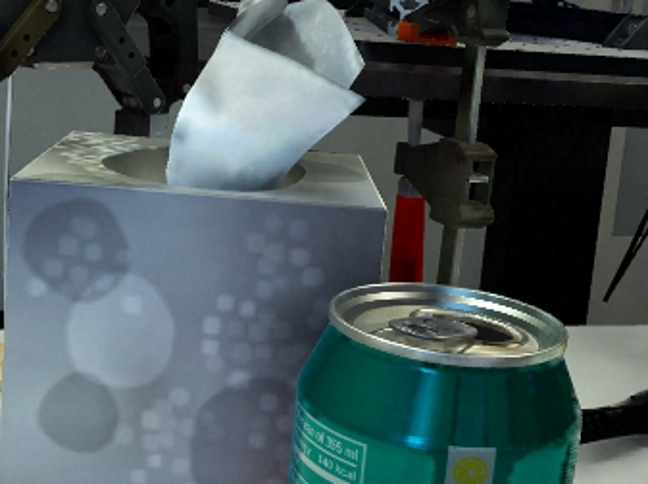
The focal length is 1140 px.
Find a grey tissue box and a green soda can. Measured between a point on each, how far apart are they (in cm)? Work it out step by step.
Grey tissue box: at (158, 371), depth ≈ 34.4 cm
Green soda can: at (435, 387), depth ≈ 23.4 cm
Offset in the image plane ≈ 7.0 cm
Depth offset = 34.4 - 23.4 = 11.0 cm
Total distance = √(offset in the image plane² + depth offset²) = √(7.0² + 11.0²) = 13.0 cm
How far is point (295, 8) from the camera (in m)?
0.392
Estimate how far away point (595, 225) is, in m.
0.794
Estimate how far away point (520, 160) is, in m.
0.770
